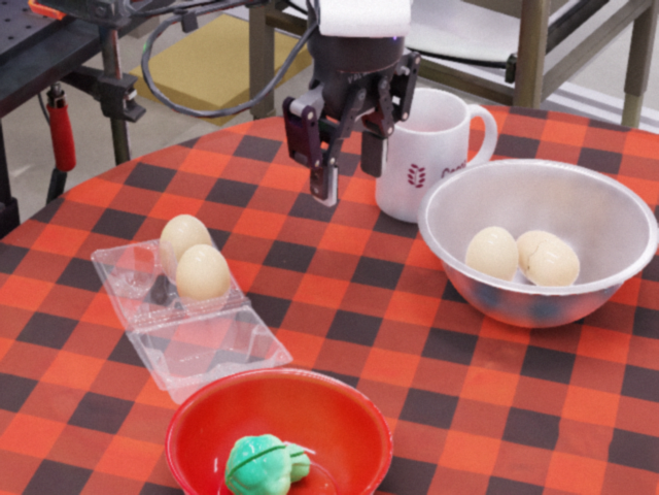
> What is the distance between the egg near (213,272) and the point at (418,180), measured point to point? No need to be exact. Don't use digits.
twenty-three centimetres
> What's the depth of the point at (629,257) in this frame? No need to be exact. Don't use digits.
one hundred thirty-seven centimetres
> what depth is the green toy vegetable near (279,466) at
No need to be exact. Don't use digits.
one hundred sixteen centimetres
